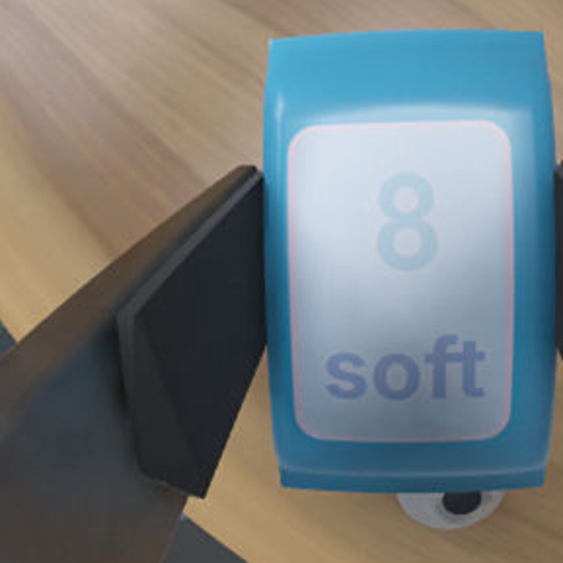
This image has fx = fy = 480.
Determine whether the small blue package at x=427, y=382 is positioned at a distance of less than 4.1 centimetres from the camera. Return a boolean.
false
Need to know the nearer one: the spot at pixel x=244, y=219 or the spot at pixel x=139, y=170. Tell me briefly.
The spot at pixel x=244, y=219.
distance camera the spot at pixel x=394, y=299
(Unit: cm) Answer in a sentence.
It's roughly 7.8 centimetres from the lens.
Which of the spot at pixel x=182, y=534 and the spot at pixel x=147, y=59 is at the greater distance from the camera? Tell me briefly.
Probably the spot at pixel x=182, y=534.
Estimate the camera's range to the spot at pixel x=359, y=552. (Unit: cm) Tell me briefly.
Depth: 28.4 centimetres.
